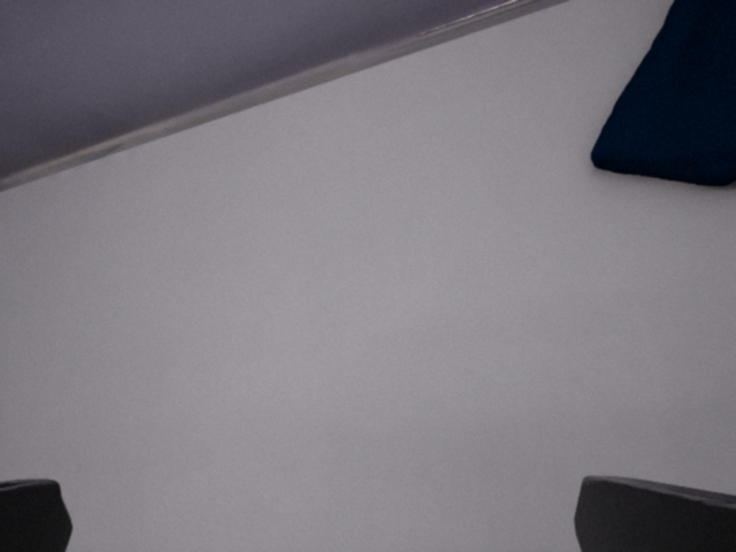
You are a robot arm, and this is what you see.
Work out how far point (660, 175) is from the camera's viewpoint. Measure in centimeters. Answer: 37.7 cm
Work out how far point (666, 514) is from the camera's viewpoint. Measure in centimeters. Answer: 7.8 cm
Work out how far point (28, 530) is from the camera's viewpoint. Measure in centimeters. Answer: 9.7 cm
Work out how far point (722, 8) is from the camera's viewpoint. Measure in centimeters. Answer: 38.7 cm
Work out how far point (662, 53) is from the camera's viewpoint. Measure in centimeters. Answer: 38.9 cm
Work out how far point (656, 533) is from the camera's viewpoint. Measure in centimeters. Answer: 8.1 cm
